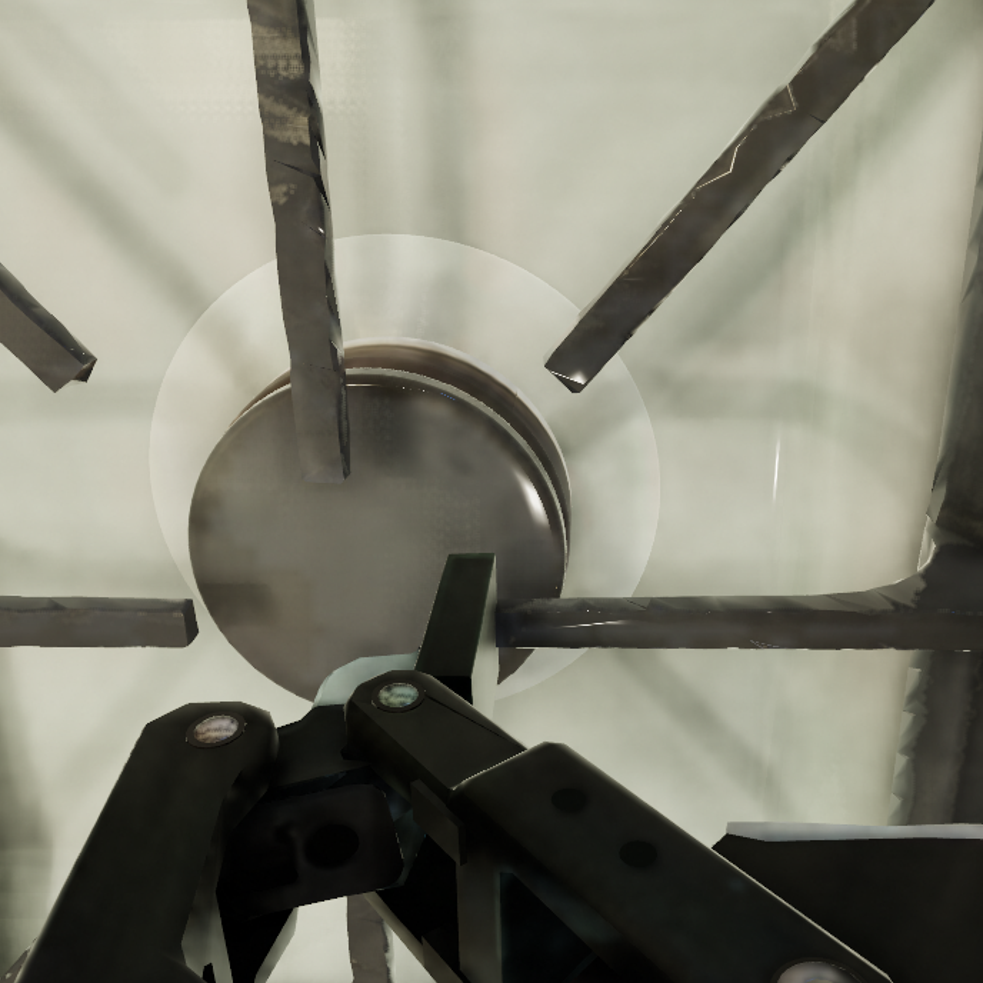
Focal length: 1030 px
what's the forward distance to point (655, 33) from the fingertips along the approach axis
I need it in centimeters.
3.9 centimeters
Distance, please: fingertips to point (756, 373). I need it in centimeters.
4.6 centimeters
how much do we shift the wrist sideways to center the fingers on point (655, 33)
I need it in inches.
left 0.6 inches
